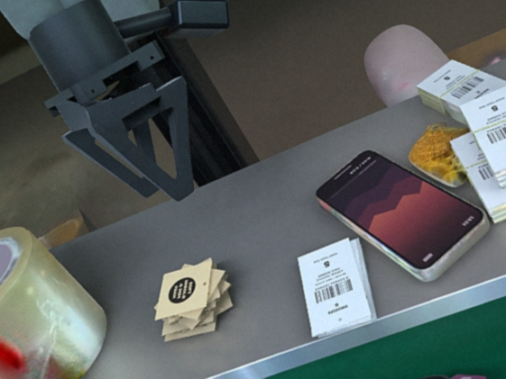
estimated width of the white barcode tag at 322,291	1.8in.
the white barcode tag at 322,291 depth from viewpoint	19.6in.
